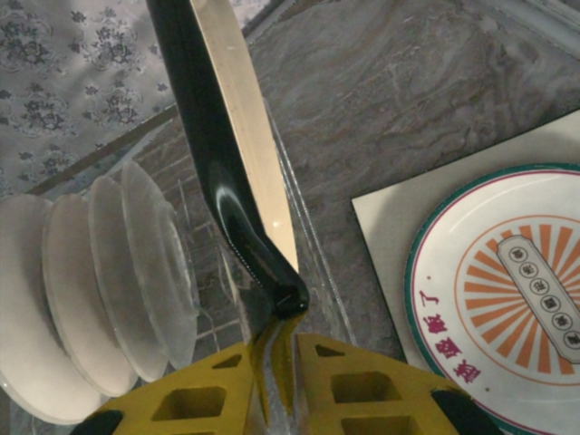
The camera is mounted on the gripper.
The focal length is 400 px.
lens-to-wire dish rack near x=149, y=123 distance:
15.0 inches
lens-to-curved slab near x=228, y=148 distance:
1.4 inches
point x=146, y=65 vs point x=381, y=345 nearer camera:
point x=381, y=345
